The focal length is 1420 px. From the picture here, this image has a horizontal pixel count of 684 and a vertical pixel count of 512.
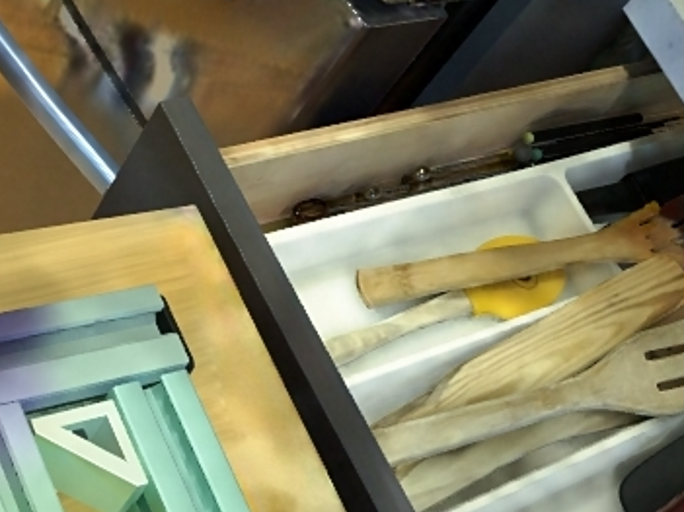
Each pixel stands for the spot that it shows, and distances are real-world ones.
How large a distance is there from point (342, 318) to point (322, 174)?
89 millimetres

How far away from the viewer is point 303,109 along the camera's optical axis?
920 mm

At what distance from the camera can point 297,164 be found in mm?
822

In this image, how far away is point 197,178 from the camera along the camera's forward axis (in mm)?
733

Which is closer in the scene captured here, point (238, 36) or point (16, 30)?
point (238, 36)

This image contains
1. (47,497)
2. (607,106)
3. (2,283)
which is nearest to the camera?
(47,497)

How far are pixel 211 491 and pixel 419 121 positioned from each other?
35.5cm

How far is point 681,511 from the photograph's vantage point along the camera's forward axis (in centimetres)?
85.9

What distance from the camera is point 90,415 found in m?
0.566

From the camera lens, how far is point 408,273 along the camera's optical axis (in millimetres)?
890

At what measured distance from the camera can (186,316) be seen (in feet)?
2.158

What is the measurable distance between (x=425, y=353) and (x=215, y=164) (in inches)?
6.98

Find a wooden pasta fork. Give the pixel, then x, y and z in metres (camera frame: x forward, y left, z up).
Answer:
(601, 248), at (0.932, -0.172, 0.005)

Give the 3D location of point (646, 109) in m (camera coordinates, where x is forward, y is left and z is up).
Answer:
(1.062, -0.230, 0.111)

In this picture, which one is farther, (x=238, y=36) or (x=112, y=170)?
(x=112, y=170)

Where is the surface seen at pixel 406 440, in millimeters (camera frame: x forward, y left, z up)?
(802, -36, -105)

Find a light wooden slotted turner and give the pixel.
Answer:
[638, 392]

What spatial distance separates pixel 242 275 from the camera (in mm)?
720

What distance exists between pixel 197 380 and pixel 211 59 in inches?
14.89
